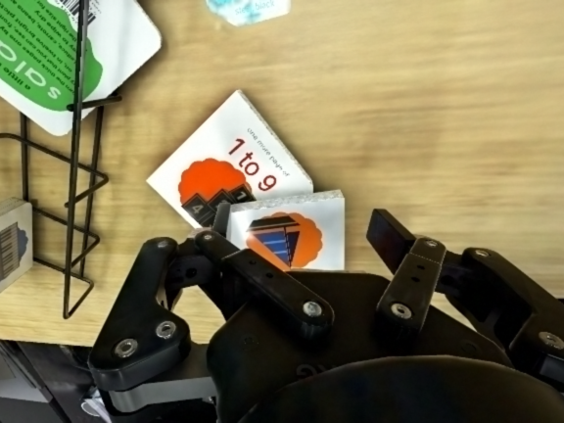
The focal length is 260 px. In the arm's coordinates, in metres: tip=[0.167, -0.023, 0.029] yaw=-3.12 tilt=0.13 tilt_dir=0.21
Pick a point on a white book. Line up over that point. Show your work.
White book: at (249, 146)
Spot straight below the gripper: (297, 204)
Error right in the image ≈ -0.037 m
Error up in the image ≈ 0.036 m
Image right, in the arm's axes = (cos(yaw), sin(yaw)) = (cos(-3.12), sin(-3.12)) = (-1.000, -0.022)
Image up, in the arm's axes = (-sin(yaw), cos(yaw)) = (0.022, -1.000)
Move = error right × image right + error up × image up = -0.037 × (-1.000, -0.022) + 0.036 × (0.022, -1.000) = (0.038, -0.035) m
New position = tip + move = (0.167, -0.023) + (0.038, -0.035) = (0.205, -0.058) m
Distance to move = √(0.038² + (-0.035)²) = 0.052 m
Lined up before the move (within 0.02 m)? 0.052 ≥ 0.02, so no
